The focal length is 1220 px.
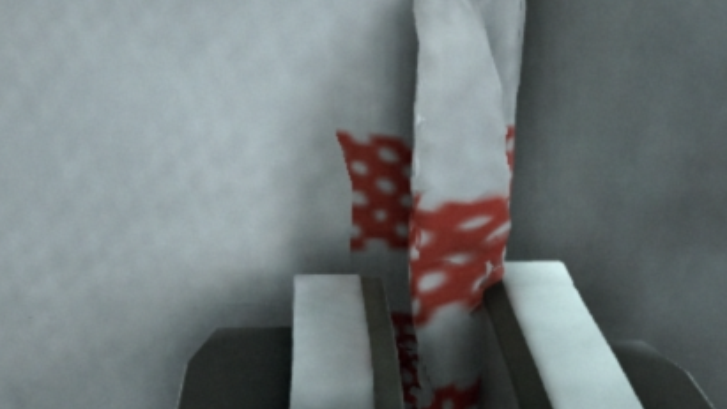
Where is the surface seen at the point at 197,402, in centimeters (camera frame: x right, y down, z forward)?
(-1.0, 1.2, 7.3)

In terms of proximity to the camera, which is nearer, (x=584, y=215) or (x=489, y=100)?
(x=489, y=100)

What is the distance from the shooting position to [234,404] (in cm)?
7.3

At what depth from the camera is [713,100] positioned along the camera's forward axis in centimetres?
9.9

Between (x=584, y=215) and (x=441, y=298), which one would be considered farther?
(x=584, y=215)

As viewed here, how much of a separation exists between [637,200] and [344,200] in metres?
0.026

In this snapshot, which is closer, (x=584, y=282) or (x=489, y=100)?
(x=489, y=100)

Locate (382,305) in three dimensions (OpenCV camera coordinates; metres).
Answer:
(0.001, 0.007, 0.081)

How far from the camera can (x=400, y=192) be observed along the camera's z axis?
90mm

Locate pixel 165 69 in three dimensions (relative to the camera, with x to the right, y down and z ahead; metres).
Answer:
(-0.014, -0.009, 0.085)

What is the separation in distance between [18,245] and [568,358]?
0.133 ft

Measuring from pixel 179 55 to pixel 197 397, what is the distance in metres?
0.025

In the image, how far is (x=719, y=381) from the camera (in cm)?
10.6

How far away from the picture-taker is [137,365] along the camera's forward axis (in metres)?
0.092

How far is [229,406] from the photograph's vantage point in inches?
2.86

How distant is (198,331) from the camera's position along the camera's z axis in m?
0.092

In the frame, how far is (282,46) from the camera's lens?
0.085 meters

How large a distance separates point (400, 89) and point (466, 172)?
0.012 meters

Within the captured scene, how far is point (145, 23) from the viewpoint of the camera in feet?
0.273

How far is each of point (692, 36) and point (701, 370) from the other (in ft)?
0.095
